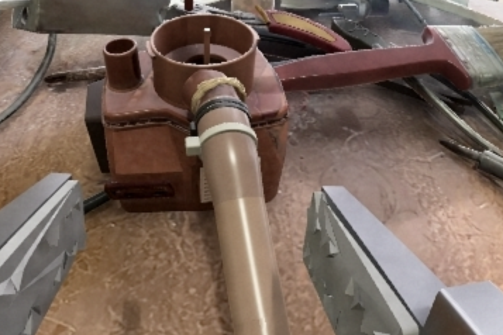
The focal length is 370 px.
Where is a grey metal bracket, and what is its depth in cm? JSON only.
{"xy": [103, 0], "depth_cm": 22.4}
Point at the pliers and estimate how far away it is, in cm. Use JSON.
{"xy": [314, 35], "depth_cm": 24.5}
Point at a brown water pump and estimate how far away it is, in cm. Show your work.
Position in the image: (137, 90)
Opposite edges: (86, 127), (285, 100)
Span in pixels = sqrt((285 - 86)^2 + (127 - 100)^2) = 201 px
True span ≈ 9.1 cm
Depth = focal length * true span / span in pixels = 370 * 9.1 / 201 = 16.8 cm
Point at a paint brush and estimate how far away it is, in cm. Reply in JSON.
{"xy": [493, 62], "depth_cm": 21.3}
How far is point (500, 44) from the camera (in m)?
0.23
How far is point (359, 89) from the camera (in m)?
0.25
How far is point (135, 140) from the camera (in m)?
0.15
